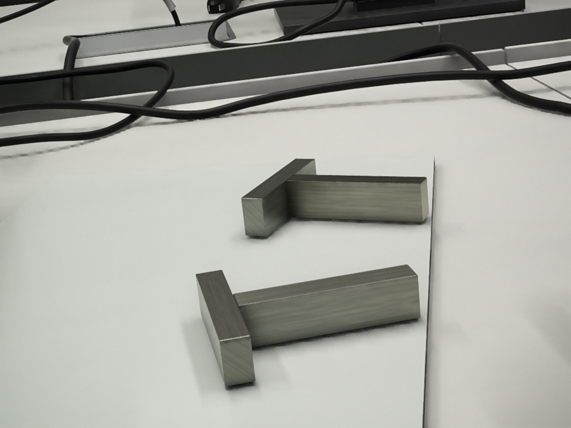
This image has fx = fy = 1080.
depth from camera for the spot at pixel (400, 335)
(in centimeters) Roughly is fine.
35cm
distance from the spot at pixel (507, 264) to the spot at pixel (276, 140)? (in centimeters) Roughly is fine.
25cm
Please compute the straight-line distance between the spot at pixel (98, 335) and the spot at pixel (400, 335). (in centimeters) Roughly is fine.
10cm
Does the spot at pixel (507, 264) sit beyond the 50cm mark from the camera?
no
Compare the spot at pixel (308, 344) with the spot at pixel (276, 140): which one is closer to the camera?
the spot at pixel (308, 344)
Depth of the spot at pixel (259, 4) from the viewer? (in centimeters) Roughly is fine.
104cm
